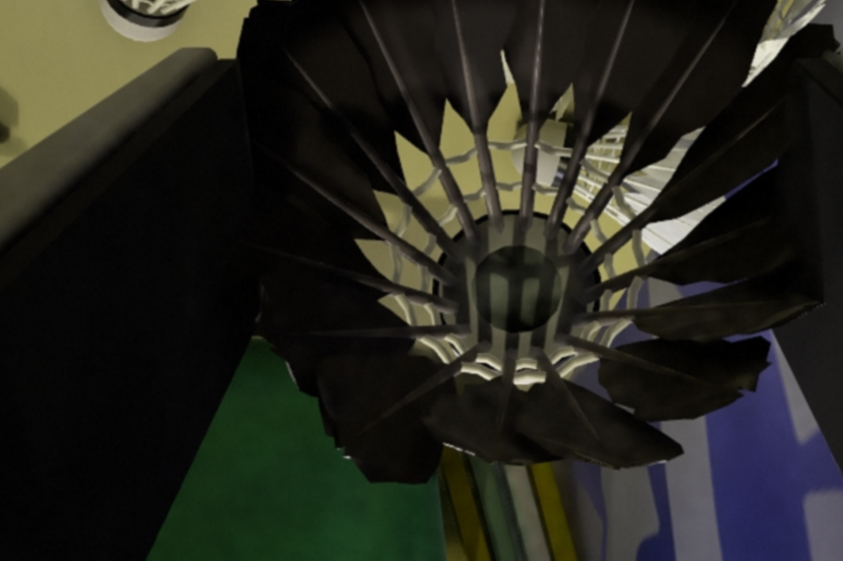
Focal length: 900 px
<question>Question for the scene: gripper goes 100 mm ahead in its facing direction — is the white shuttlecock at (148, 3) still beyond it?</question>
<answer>Yes</answer>
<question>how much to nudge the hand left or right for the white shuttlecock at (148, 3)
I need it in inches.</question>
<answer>Left 4.3 in</answer>
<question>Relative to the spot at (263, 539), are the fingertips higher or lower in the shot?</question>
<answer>Higher</answer>
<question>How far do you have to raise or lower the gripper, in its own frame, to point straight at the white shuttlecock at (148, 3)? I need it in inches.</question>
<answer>Down 0.7 in</answer>
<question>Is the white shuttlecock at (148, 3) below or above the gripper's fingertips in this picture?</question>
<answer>Above</answer>
